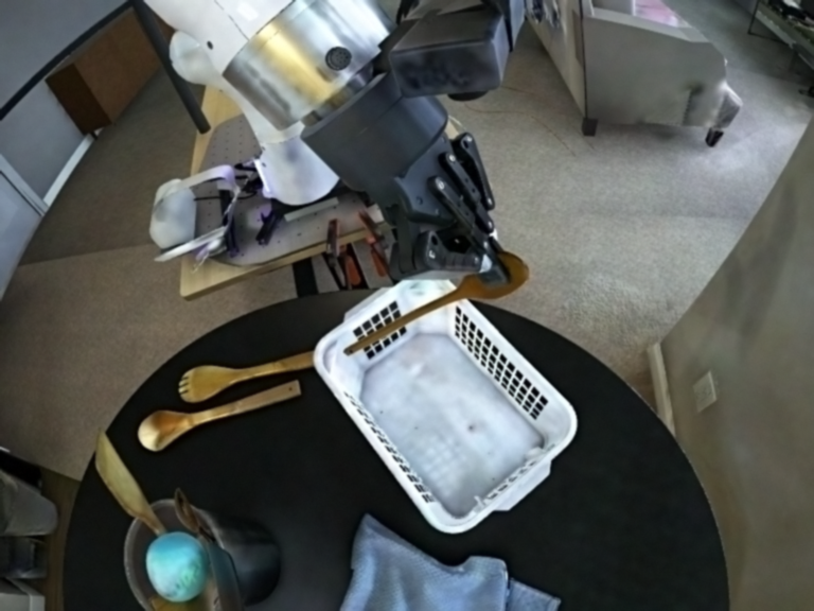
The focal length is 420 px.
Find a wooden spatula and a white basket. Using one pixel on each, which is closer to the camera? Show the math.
Wooden spatula: pixel (129, 496), depth: about 33.8 cm
White basket: pixel (448, 446), depth: about 53.2 cm
Comparison: 33.8 < 53.2
Closer: wooden spatula
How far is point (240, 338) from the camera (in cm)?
66.2
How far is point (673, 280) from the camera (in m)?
1.420
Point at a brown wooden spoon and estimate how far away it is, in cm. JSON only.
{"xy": [466, 292], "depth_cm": 33.3}
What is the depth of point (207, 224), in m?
0.852
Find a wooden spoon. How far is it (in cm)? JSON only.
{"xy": [152, 432], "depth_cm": 59.1}
